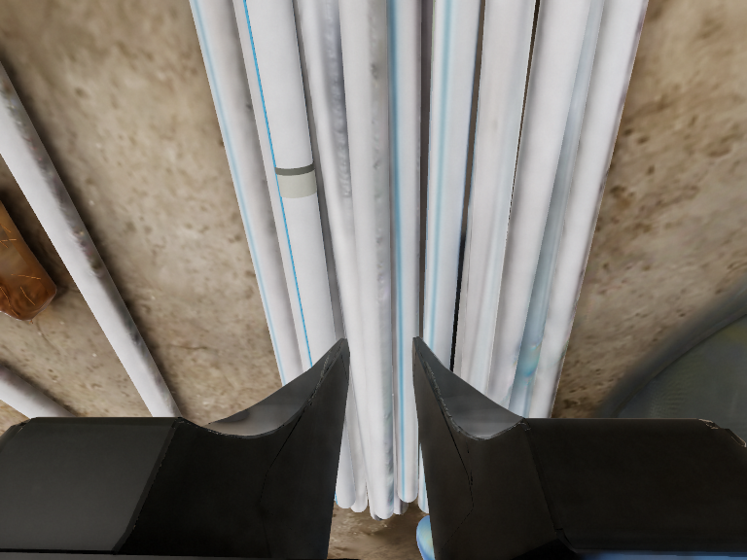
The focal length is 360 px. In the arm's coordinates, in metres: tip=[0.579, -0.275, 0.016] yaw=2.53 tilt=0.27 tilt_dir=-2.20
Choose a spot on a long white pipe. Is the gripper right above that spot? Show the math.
Long white pipe: pixel (267, 41)
Spot straight below the gripper: (380, 281)
Error right in the picture ≈ -0.036 m
Error up in the picture ≈ 0.100 m
Picture right, in the arm's axes = (cos(yaw), sin(yaw)) = (cos(2.53), sin(2.53)) = (-0.819, 0.574)
Picture up, in the arm's axes = (-sin(yaw), cos(yaw)) = (-0.574, -0.819)
Move = error right · picture right + error up · picture up = -0.036 · (-0.819, 0.574) + 0.100 · (-0.574, -0.819) = (-0.028, -0.103) m
Goal = tip + move = (0.579, -0.275) + (-0.028, -0.103) = (0.551, -0.378) m
Distance to move = √((-0.028)² + (-0.103)²) = 0.107 m
Lined up (within 0.02 m)? 0.107 ≥ 0.02, so no
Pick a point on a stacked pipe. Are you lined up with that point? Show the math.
Stacked pipe: pixel (456, 19)
Spot straight below the gripper: (380, 281)
Error right in the picture ≈ 0.029 m
Error up in the picture ≈ 0.103 m
Picture right, in the arm's axes = (cos(yaw), sin(yaw)) = (cos(2.53), sin(2.53)) = (-0.819, 0.574)
Picture up, in the arm's axes = (-sin(yaw), cos(yaw)) = (-0.574, -0.819)
Move = error right · picture right + error up · picture up = 0.029 · (-0.819, 0.574) + 0.103 · (-0.574, -0.819) = (-0.083, -0.068) m
Goal = tip + move = (0.579, -0.275) + (-0.083, -0.068) = (0.496, -0.343) m
Distance to move = √((-0.083)² + (-0.068)²) = 0.107 m
Lined up (within 0.02 m)? 0.107 ≥ 0.02, so no
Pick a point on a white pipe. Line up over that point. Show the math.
White pipe: pixel (53, 207)
Spot straight below the gripper: (380, 281)
Error right in the picture ≈ -0.163 m
Error up in the picture ≈ 0.036 m
Picture right, in the arm's axes = (cos(yaw), sin(yaw)) = (cos(2.53), sin(2.53)) = (-0.819, 0.574)
Picture up, in the arm's axes = (-sin(yaw), cos(yaw)) = (-0.574, -0.819)
Move = error right · picture right + error up · picture up = -0.163 · (-0.819, 0.574) + 0.036 · (-0.574, -0.819) = (0.113, -0.123) m
Goal = tip + move = (0.579, -0.275) + (0.113, -0.123) = (0.692, -0.398) m
Distance to move = √(0.113² + (-0.123)²) = 0.167 m
Lined up before the move (within 0.02 m)? 0.167 ≥ 0.02, so no
